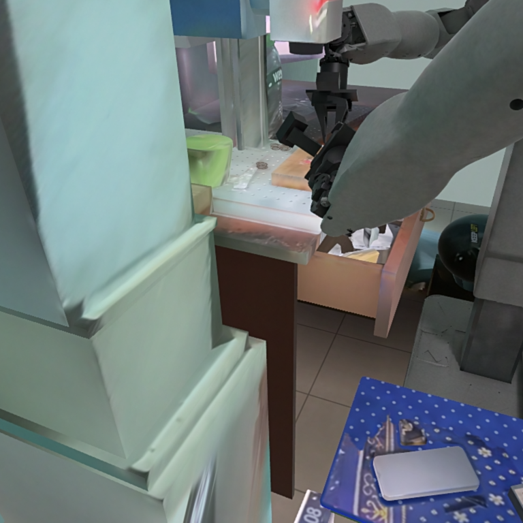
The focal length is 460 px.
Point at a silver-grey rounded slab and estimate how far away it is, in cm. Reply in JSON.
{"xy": [389, 468], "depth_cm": 74.3}
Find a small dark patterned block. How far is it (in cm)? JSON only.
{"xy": [408, 429], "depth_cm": 80.9}
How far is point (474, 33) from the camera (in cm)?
34.3
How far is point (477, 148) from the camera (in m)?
0.391
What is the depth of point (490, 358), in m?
1.123
